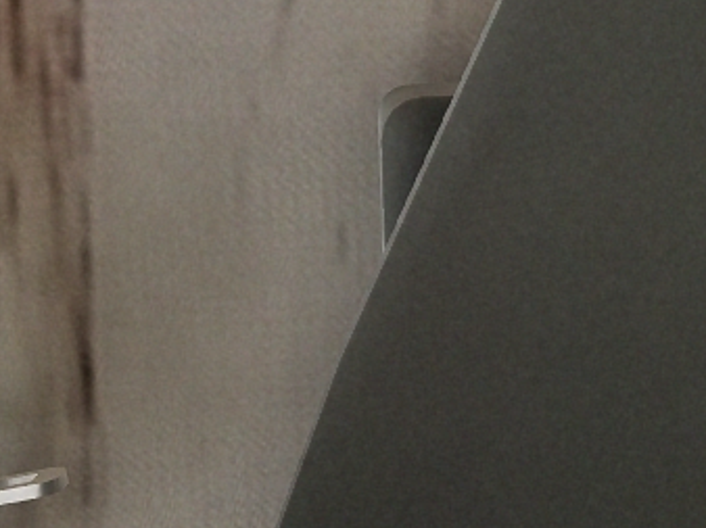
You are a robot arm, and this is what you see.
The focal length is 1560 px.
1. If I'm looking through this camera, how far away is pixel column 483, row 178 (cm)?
Somewhere near 10.0 cm.
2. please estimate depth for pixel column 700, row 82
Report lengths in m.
Its depth is about 0.100 m.
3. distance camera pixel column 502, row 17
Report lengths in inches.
3.9 in or so.
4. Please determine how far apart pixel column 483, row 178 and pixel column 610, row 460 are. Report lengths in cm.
Somewhere around 2.0 cm.
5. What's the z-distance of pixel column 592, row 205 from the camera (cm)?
Somewhere near 10.1 cm.
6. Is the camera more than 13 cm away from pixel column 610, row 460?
no
